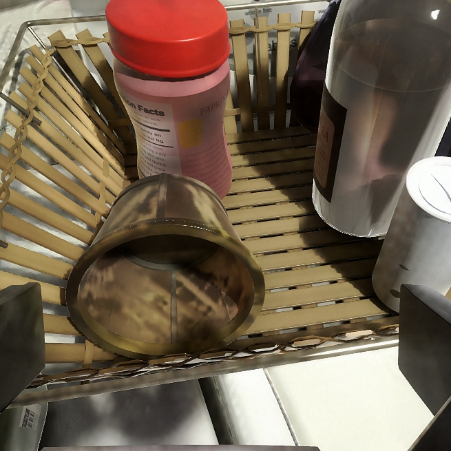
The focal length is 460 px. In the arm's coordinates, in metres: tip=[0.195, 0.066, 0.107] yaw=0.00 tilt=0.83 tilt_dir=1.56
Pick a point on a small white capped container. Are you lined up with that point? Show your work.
Small white capped container: at (433, 189)
Going straight down, the gripper lands at: (228, 369)
Gap right in the image ≈ 0.090 m
Gap up in the image ≈ 0.082 m
Image right, in the arm's axes = (cos(yaw), sin(yaw)) = (cos(0.00), sin(0.00)) = (1.000, 0.000)
Image up, in the arm's axes = (-sin(yaw), cos(yaw)) = (0.000, 1.000)
Move = gap right × image right + gap up × image up = 0.090 × (1.000, 0.000) + 0.082 × (0.000, 1.000) = (0.090, 0.082) m
Target = tip + move = (0.195, 0.066) + (0.090, 0.082) = (0.285, 0.148) m
Length of the move = √(0.090² + 0.082²) = 0.122 m
Lined up (within 0.02 m)? 0.122 ≥ 0.02, so no
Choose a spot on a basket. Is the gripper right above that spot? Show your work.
Basket: at (299, 343)
Going straight down, the gripper lands at: (228, 369)
Gap right in the image ≈ 0.026 m
Gap up in the image ≈ 0.014 m
Image right, in the arm's axes = (cos(yaw), sin(yaw)) = (cos(0.00), sin(0.00)) = (1.000, 0.000)
Image up, in the arm's axes = (-sin(yaw), cos(yaw)) = (0.000, 1.000)
Move = gap right × image right + gap up × image up = 0.026 × (1.000, 0.000) + 0.014 × (0.000, 1.000) = (0.026, 0.014) m
Target = tip + move = (0.195, 0.066) + (0.026, 0.014) = (0.221, 0.080) m
Length of the move = √(0.026² + 0.014²) = 0.030 m
Lined up (within 0.02 m)? 0.030 ≥ 0.02, so no
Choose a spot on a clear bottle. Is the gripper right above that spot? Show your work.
Clear bottle: at (403, 82)
Going straight down, the gripper lands at: (228, 369)
Gap right in the image ≈ 0.075 m
Gap up in the image ≈ 0.115 m
Image right, in the arm's axes = (cos(yaw), sin(yaw)) = (cos(0.00), sin(0.00)) = (1.000, 0.000)
Image up, in the arm's axes = (-sin(yaw), cos(yaw)) = (0.000, 1.000)
Move = gap right × image right + gap up × image up = 0.075 × (1.000, 0.000) + 0.115 × (0.000, 1.000) = (0.075, 0.115) m
Target = tip + move = (0.195, 0.066) + (0.075, 0.115) = (0.270, 0.181) m
Length of the move = √(0.075² + 0.115²) = 0.137 m
Lined up (within 0.02 m)? 0.137 ≥ 0.02, so no
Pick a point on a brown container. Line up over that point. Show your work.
Brown container: at (173, 289)
Going straight down, the gripper lands at: (228, 369)
Gap right in the image ≈ -0.036 m
Gap up in the image ≈ 0.077 m
Image right, in the arm's axes = (cos(yaw), sin(yaw)) = (cos(0.00), sin(0.00)) = (1.000, 0.000)
Image up, in the arm's axes = (-sin(yaw), cos(yaw)) = (0.000, 1.000)
Move = gap right × image right + gap up × image up = -0.036 × (1.000, 0.000) + 0.077 × (0.000, 1.000) = (-0.036, 0.077) m
Target = tip + move = (0.195, 0.066) + (-0.036, 0.077) = (0.159, 0.143) m
Length of the move = √((-0.036)² + 0.077²) = 0.085 m
Lined up before the move (within 0.02 m)? 0.085 ≥ 0.02, so no
